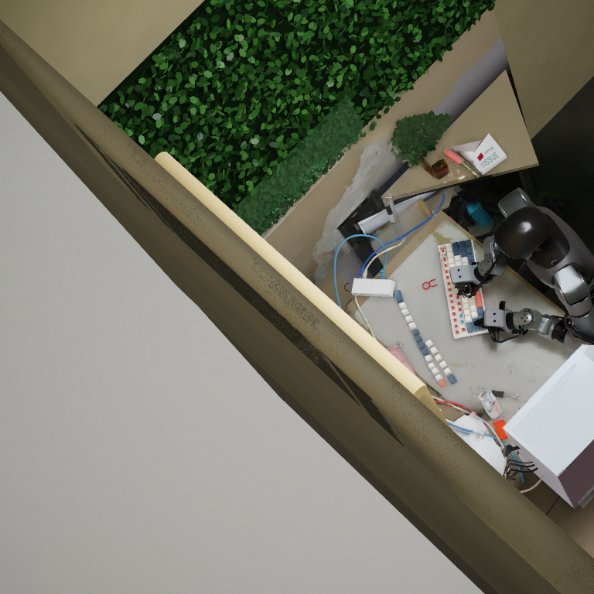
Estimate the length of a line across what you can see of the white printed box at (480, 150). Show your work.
Actual size ≈ 10.4 cm
Edges: (467, 161), (494, 140)
Size in pixels = √((494 - 467)² + (161 - 140)²) = 34 px
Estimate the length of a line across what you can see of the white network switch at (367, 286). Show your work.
Actual size ≈ 12.2 cm
Edges: (352, 286), (393, 288)
Size in pixels = √((393 - 352)² + (288 - 286)²) = 41 px
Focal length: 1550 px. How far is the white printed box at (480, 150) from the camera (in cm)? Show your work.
Depth = focal length × actual size / size in pixels = 1550 × 10.4 / 34 = 474.1 cm
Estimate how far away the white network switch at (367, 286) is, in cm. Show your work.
Depth = focal length × actual size / size in pixels = 1550 × 12.2 / 41 = 461.2 cm
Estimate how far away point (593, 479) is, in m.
4.114
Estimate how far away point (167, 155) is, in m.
3.381
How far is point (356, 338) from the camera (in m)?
3.101
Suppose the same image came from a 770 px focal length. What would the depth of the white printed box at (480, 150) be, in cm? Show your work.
Depth = focal length × actual size / size in pixels = 770 × 10.4 / 34 = 235.5 cm
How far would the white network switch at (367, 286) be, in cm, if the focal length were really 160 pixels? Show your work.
Depth = focal length × actual size / size in pixels = 160 × 12.2 / 41 = 47.6 cm
